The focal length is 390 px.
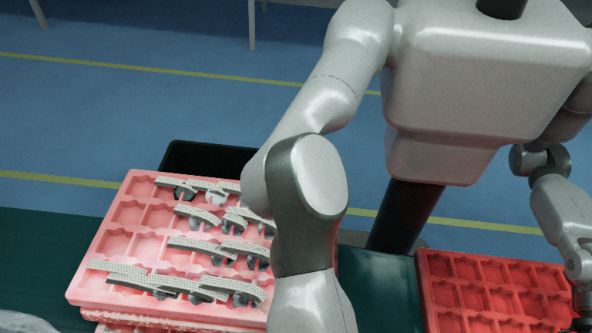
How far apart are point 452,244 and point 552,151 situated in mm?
1113

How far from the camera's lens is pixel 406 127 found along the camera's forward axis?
0.718m

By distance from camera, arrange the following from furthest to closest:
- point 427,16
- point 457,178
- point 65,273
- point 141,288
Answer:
point 65,273 → point 457,178 → point 141,288 → point 427,16

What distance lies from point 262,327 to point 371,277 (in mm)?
323

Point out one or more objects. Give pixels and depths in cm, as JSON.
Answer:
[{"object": "watch", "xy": [125, 272], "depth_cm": 75.7}]

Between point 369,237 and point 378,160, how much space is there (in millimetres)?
1172

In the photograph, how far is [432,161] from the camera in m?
0.804

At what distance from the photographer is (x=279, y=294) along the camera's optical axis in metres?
0.416

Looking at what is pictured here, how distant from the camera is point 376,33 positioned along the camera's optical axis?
0.596 m

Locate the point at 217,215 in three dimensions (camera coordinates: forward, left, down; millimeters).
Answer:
(888, 180, 113)

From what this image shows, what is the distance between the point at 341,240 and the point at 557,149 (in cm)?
89.0

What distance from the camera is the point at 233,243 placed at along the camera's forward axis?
2.677 ft

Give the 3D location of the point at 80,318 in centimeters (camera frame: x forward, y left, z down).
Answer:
(82.5, 46.1, 32.6)

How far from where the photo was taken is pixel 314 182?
0.410 metres

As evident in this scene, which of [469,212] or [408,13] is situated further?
[469,212]

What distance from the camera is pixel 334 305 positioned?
411 mm

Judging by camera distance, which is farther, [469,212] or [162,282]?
[469,212]

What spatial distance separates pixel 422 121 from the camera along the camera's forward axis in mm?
702
